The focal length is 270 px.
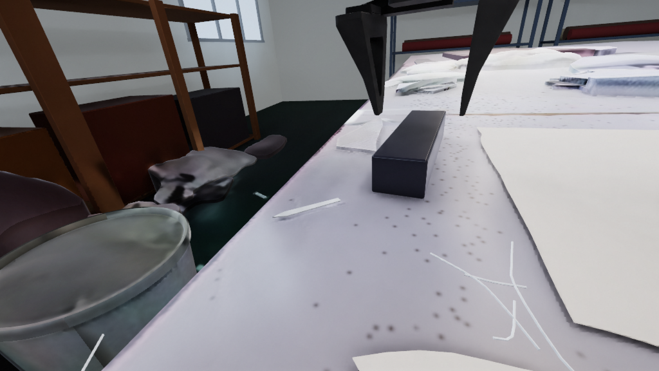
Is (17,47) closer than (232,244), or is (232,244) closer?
(232,244)

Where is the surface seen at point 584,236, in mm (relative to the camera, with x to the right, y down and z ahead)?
(119, 24, 127)

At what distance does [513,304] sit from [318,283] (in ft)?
0.242

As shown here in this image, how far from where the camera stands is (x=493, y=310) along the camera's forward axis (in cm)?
9.8

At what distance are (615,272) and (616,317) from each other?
26 millimetres

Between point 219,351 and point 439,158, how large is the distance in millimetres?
208

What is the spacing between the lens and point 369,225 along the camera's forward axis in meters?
0.152

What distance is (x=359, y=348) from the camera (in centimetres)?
8.9

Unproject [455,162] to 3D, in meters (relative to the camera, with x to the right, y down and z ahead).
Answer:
(0.104, -0.019, 0.223)

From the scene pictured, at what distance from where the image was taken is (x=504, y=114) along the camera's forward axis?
0.352 metres

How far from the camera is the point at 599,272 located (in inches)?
4.25

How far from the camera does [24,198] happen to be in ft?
3.846

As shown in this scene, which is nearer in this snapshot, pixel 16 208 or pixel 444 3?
pixel 444 3

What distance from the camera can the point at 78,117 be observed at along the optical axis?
4.910 ft

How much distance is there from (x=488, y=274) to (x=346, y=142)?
19.1cm

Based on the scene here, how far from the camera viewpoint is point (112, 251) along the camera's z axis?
2.376 ft

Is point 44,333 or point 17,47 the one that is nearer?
point 44,333
